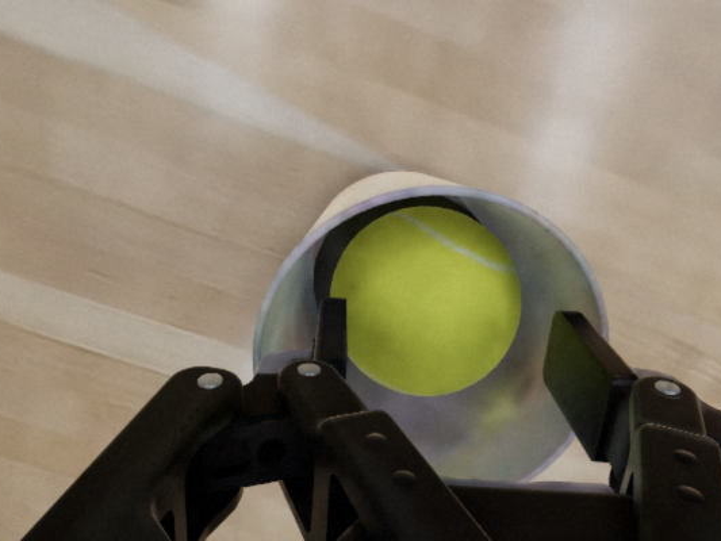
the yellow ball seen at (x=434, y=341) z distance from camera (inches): 6.9
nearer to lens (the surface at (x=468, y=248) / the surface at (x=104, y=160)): surface at (x=468, y=248)
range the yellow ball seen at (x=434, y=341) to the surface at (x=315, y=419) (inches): 3.1
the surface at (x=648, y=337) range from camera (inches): 11.8
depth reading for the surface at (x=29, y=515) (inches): 12.9
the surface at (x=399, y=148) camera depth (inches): 10.5
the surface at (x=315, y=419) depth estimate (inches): 4.0
